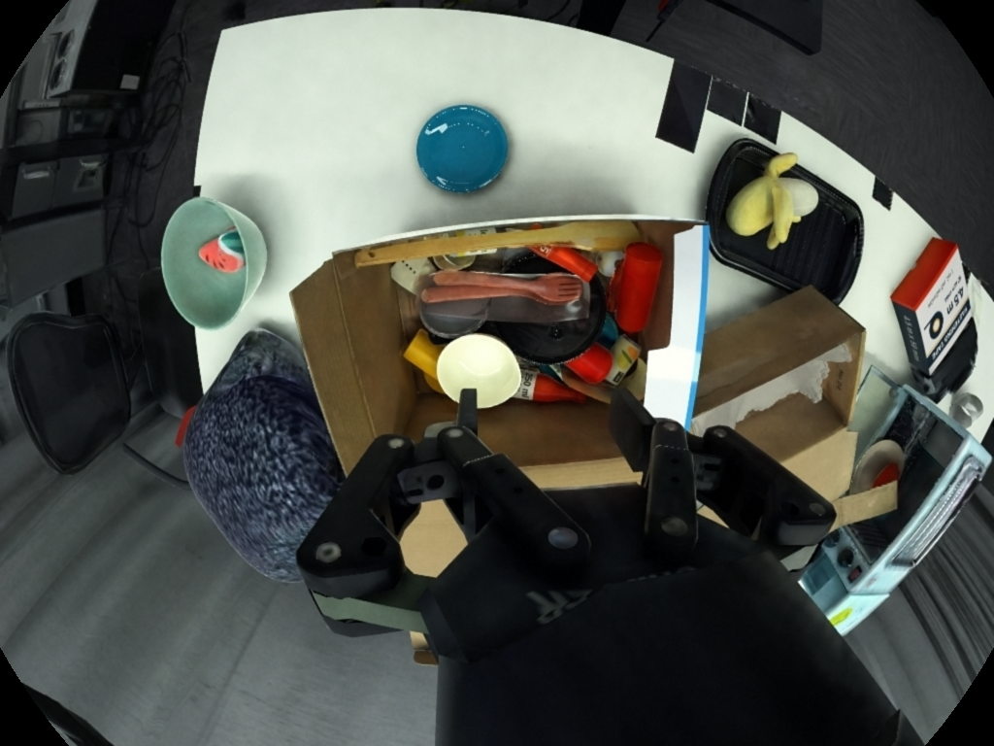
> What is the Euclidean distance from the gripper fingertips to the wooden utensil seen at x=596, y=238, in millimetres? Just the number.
248
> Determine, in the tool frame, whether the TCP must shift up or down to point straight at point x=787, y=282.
up
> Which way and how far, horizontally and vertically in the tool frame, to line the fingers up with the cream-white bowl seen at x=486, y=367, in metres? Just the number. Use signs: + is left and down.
0.020, 0.069
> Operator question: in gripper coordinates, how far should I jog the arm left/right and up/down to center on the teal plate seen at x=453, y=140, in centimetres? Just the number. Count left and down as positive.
5.3, -17.7
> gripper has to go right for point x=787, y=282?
yep
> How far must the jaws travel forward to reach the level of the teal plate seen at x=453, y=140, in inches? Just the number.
11.1
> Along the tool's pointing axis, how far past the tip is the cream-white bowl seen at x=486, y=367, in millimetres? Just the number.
236
